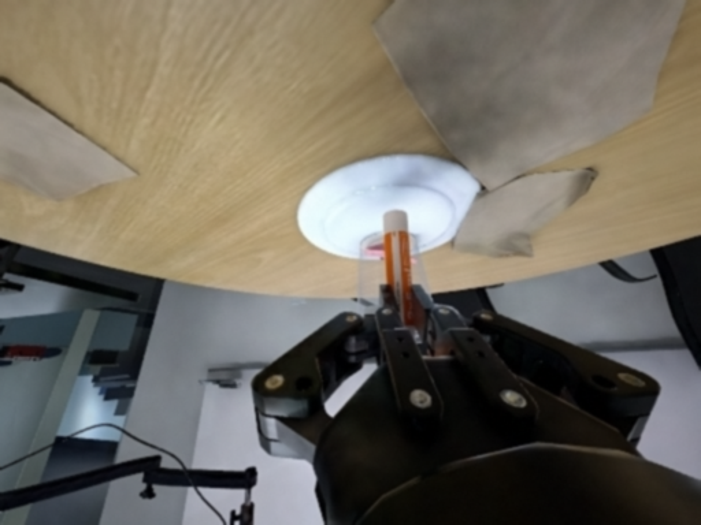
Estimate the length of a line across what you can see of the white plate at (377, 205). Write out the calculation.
Real size ≈ 16.6 cm
Edges: (297, 213), (473, 197)
Size in the image = √((473 − 297)² + (213 − 197)²) = 177 px
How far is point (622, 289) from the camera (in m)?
0.98
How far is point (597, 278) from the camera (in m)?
1.02
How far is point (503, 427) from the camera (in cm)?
6.6
